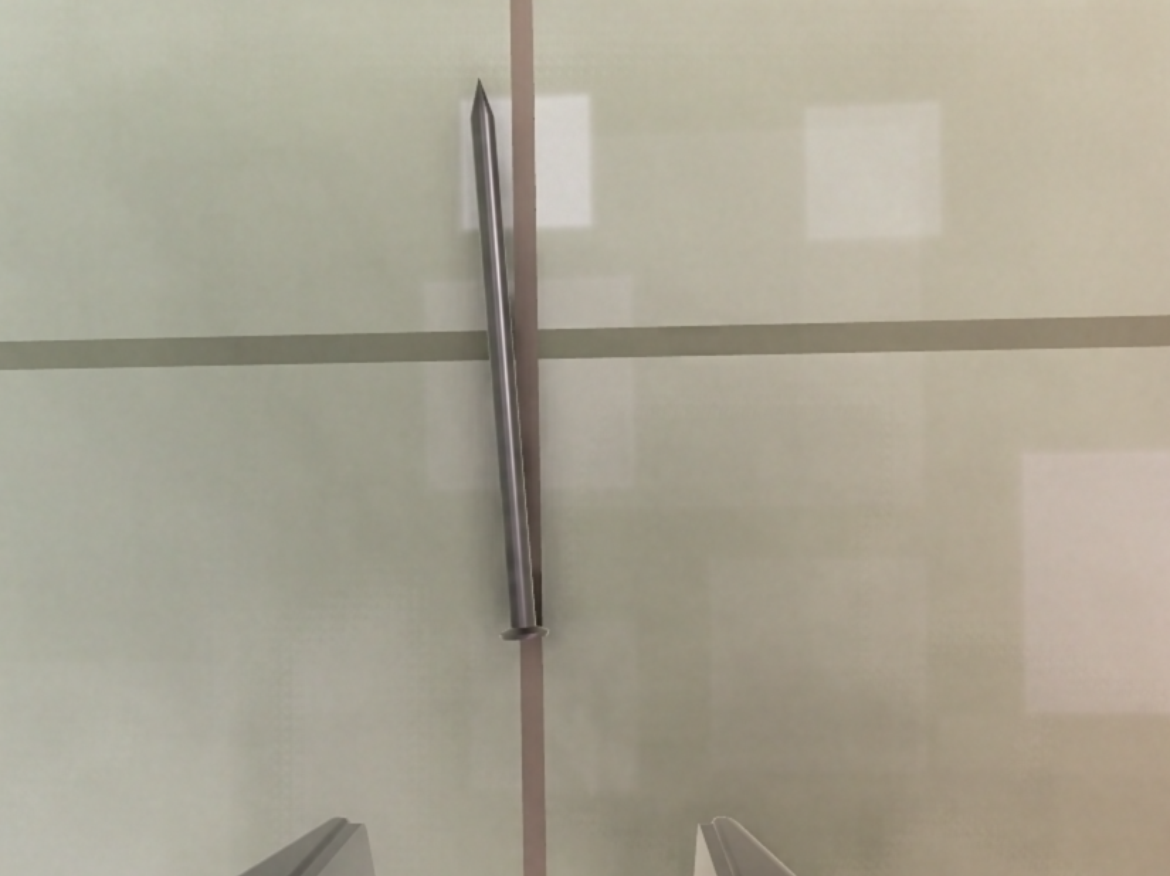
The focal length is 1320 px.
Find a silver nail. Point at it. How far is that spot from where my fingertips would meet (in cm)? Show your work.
Where the fingertips would meet: at (533, 857), depth ≈ 10.3 cm
Silver nail: at (488, 201), depth ≈ 17.5 cm
Ahead = object depth - fingertip depth = 17.5 - 10.3 = 7.2 cm
Right of the fingertips ≈ -1.0 cm
Down from the fingertips ≈ -6.5 cm
Straight-line distance = sqrt(ahead^2 + right^2 + down^2) = sqrt(7.2^2 + (-1.0)^2 + (-6.5)^2) = 9.8 cm
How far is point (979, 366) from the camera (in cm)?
17.2
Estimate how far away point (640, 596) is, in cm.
17.7
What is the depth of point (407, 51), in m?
0.180
